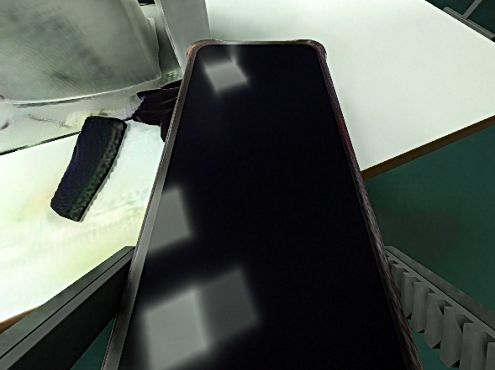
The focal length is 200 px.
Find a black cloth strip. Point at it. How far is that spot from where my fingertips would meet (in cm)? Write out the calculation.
Where the fingertips would meet: pixel (258, 264), depth ≈ 6.9 cm
Black cloth strip: pixel (106, 143), depth ≈ 14.3 cm
Ahead = object depth - fingertip depth = 14.3 - 6.9 = 7.4 cm
Right of the fingertips ≈ -10.6 cm
Down from the fingertips ≈ -5.1 cm
Total distance = sqrt(ahead^2 + right^2 + down^2) = sqrt(7.4^2 + (-10.6)^2 + (-5.1)^2) = 13.9 cm
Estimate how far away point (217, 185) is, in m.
0.073
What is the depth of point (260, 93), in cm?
9.8
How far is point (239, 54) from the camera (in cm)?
11.5
